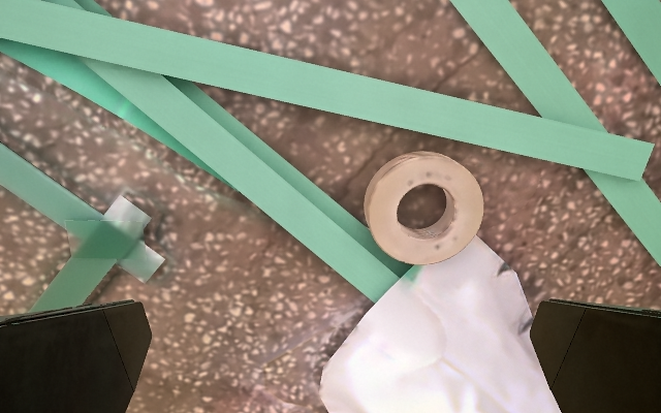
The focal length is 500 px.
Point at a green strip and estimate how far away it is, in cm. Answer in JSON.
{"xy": [254, 188], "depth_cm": 19.7}
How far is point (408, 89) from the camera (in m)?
0.187
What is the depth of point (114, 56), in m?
0.179
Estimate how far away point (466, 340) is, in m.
0.208
